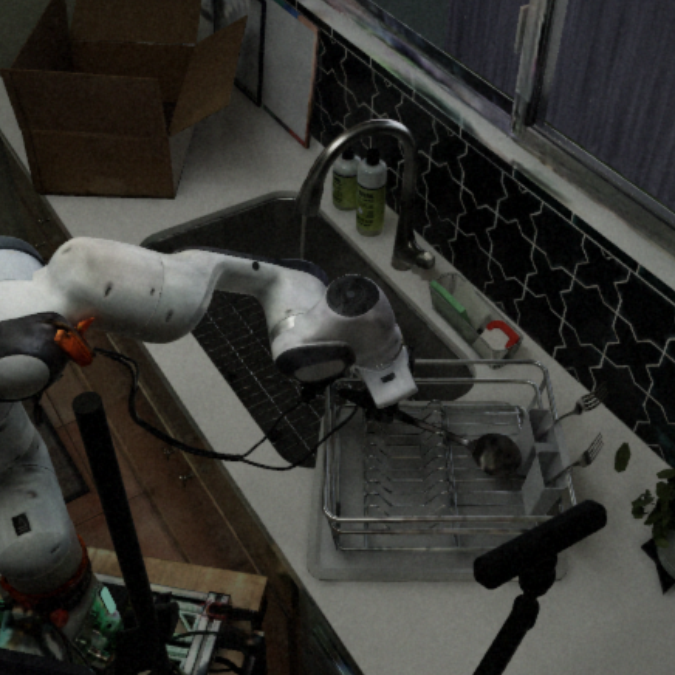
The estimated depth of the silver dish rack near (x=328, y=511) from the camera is 1.32 m.
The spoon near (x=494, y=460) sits 1.49 m from the camera.
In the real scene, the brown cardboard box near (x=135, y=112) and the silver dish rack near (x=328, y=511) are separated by 0.99 m, point to point.
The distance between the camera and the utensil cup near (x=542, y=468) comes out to 1.42 m.
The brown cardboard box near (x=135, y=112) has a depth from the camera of 1.87 m.
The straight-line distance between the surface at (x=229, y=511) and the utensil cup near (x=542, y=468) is 0.62 m.
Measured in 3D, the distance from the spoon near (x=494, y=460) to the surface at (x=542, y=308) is 0.34 m.
